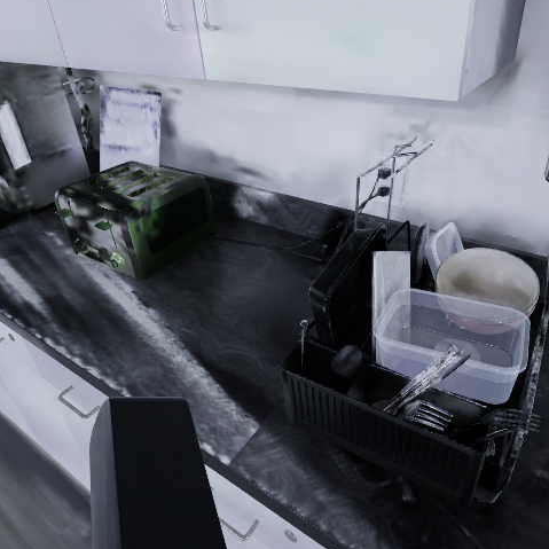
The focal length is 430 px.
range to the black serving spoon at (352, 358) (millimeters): 539
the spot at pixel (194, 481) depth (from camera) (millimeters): 173
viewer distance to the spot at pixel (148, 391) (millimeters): 758
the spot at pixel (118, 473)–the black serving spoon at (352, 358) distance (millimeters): 406
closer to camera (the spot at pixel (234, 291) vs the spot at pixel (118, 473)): spot at pixel (118, 473)
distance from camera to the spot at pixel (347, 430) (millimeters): 545
